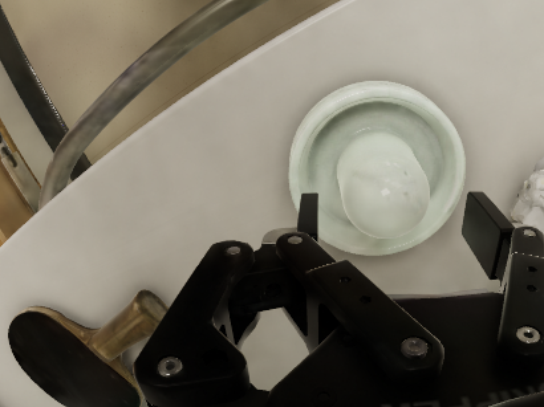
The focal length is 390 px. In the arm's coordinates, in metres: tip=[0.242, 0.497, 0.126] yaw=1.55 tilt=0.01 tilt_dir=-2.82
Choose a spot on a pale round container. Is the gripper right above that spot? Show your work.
Pale round container: at (349, 154)
Where the gripper would land: (374, 161)
Gap right in the image ≈ -0.016 m
Gap up in the image ≈ 0.012 m
Image right, in the arm's axes = (cos(yaw), sin(yaw)) = (cos(1.55), sin(1.55)) = (0.021, 1.000)
Image up, in the arm's axes = (-sin(yaw), cos(yaw)) = (-1.000, 0.021)
Move = gap right · image right + gap up · image up = -0.016 · (0.021, 1.000) + 0.012 · (-1.000, 0.021) = (-0.012, -0.016) m
Goal = tip + move = (0.242, 0.497) + (-0.012, -0.016) = (0.230, 0.481) m
Distance to move = √((-0.012)² + (-0.016)²) = 0.02000 m
Lined up (within 0.02 m)? 0.02000 ≥ 0.02, so no
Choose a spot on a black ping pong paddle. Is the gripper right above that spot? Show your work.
Black ping pong paddle: at (98, 383)
Where the gripper would land: (374, 161)
Gap right in the image ≈ -0.244 m
Gap up in the image ≈ -0.218 m
Image right, in the arm's axes = (cos(yaw), sin(yaw)) = (cos(1.55), sin(1.55)) = (0.021, 1.000)
Image up, in the arm's axes = (-sin(yaw), cos(yaw)) = (-1.000, 0.021)
Move = gap right · image right + gap up · image up = -0.244 · (0.021, 1.000) + (-0.218) · (-1.000, 0.021) = (0.213, -0.249) m
Goal = tip + move = (0.242, 0.497) + (0.213, -0.249) = (0.455, 0.248) m
Distance to move = √(0.213² + (-0.249)²) = 0.328 m
Lined up (within 0.02 m)? 0.328 ≥ 0.02, so no
